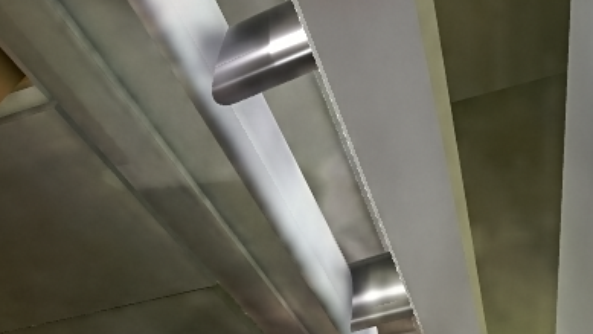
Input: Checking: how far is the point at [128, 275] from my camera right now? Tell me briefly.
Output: Approximately 57.7 cm.
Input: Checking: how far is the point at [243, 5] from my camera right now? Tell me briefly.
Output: Approximately 33.5 cm.
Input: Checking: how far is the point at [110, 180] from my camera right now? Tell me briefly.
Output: Approximately 46.3 cm.
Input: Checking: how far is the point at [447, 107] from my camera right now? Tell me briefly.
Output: Approximately 34.7 cm.
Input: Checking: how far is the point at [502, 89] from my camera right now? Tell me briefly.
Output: Approximately 106.9 cm.
